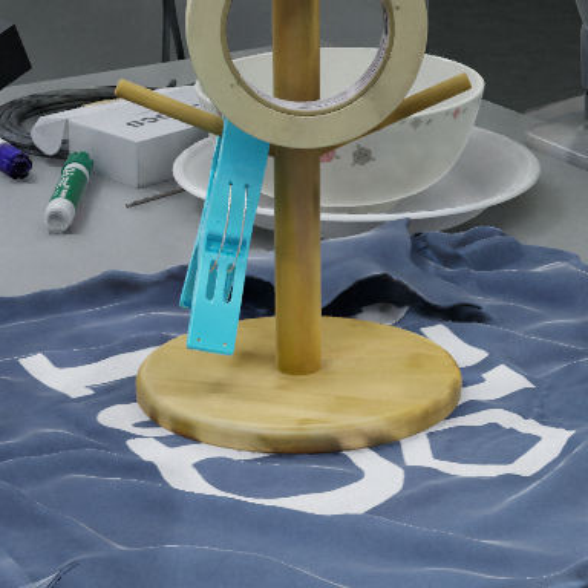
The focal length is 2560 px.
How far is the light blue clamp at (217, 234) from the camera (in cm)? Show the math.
Real size ≈ 2.8 cm
Opposite edges: (197, 231), (251, 240)
Size in the image = sqrt((251 - 197)^2 + (240 - 231)^2) = 55 px
Distance from the camera = focal length * real size / size in the image = 2560 * 2.8 / 55 = 130.3 cm
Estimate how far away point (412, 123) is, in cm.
150.6
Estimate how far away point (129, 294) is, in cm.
143.1
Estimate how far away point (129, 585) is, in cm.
108.4
